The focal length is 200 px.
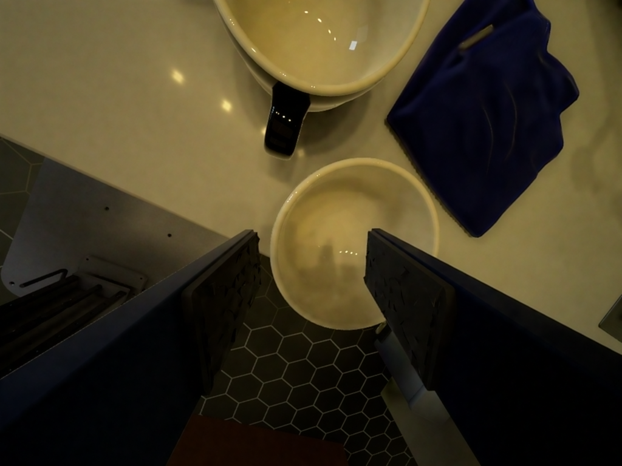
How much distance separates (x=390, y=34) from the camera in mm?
109

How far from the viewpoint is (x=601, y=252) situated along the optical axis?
252 millimetres

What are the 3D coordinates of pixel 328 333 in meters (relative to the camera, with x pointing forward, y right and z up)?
(1.271, 0.112, -0.647)

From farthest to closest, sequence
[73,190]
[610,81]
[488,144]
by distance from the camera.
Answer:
[73,190] → [610,81] → [488,144]

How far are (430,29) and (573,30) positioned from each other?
14.6 cm

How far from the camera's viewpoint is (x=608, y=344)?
0.989ft

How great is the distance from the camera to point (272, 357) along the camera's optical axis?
1231 millimetres

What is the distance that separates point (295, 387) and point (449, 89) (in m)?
1.643

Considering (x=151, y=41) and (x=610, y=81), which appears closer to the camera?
(x=151, y=41)

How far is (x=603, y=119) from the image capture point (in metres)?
0.207

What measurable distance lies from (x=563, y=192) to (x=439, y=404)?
3.974 ft

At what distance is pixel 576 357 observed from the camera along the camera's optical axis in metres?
0.021

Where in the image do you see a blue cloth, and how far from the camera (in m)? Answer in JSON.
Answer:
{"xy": [491, 58], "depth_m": 0.159}

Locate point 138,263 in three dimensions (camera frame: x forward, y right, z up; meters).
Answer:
(0.630, -0.549, -0.096)

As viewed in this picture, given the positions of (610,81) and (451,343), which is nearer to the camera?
(451,343)

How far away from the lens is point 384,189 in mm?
134

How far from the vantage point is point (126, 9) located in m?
0.121

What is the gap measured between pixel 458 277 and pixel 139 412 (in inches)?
2.27
